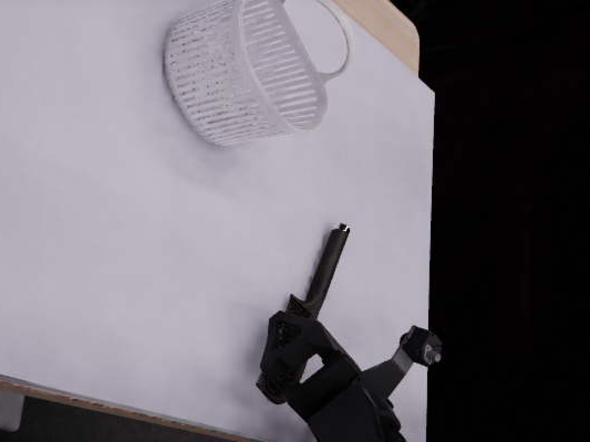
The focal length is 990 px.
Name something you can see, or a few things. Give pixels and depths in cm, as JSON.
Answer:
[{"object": "dark brown comb", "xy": [339, 243], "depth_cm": 103.7}, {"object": "white slatted basket", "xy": [190, 107], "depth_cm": 88.0}]

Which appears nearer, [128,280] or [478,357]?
[128,280]

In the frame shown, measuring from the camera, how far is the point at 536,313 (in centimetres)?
188.2

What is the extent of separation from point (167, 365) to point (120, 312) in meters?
0.069

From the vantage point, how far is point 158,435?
1.703m

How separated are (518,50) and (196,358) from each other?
1.589 meters

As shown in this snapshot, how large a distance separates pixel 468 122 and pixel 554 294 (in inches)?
19.91

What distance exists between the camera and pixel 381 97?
1.195 metres

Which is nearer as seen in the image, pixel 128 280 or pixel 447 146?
pixel 128 280

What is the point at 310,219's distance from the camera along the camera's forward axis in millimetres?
1037

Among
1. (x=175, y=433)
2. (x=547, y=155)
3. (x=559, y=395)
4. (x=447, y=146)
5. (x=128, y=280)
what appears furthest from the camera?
(x=447, y=146)

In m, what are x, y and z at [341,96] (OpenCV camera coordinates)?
(0.053, -0.141, 1.120)

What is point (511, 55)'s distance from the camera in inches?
88.80

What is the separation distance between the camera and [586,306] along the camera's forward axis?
6.020 feet

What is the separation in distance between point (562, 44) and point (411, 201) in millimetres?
1121

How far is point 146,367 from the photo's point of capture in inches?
31.91

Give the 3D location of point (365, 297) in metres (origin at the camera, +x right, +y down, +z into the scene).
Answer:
(0.079, 0.086, 1.105)

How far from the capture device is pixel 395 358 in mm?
882
